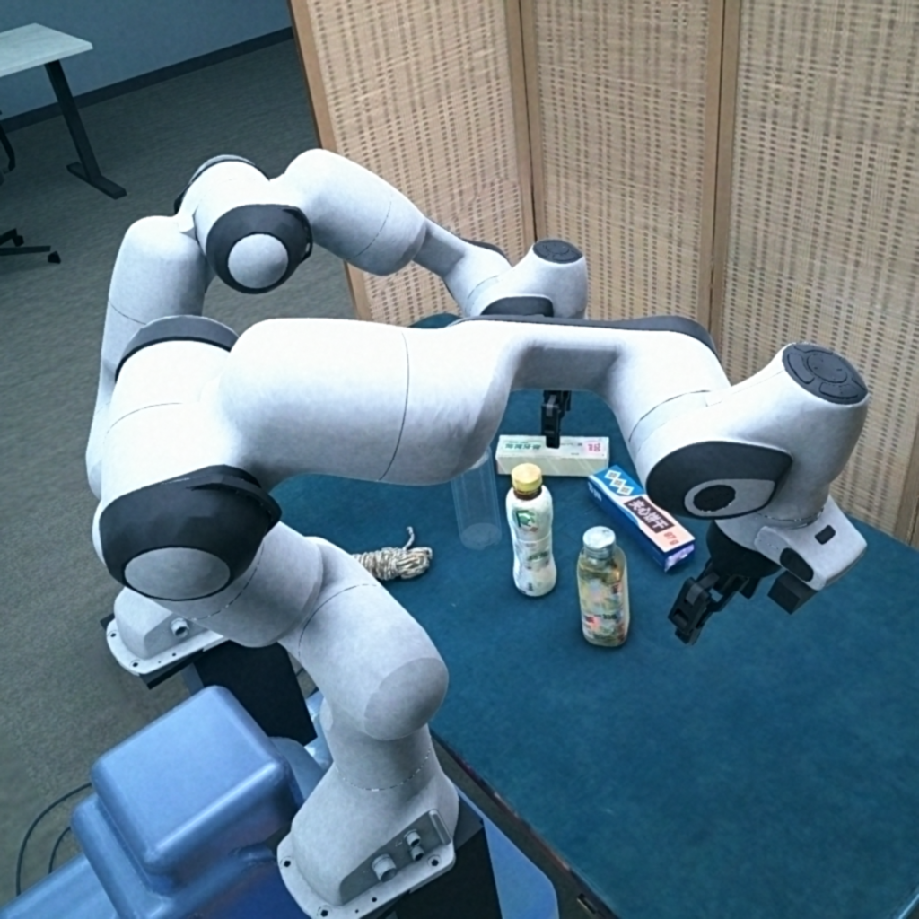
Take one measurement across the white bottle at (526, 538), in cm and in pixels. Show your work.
Physical span: about 5.6 cm
Endpoints: (512, 540), (551, 537)
Span in the image = sqrt((551 - 512)^2 + (540 - 537)^2) = 39 px
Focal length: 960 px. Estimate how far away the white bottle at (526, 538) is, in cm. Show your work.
Depth = focal length * physical span / span in the image = 960 * 5.6 / 39 = 137.8 cm
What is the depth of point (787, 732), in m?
1.187
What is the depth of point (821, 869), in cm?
105.1
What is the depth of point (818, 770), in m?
1.143
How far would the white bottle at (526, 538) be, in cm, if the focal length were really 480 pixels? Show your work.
Depth = focal length * physical span / span in the image = 480 * 5.6 / 39 = 68.9 cm
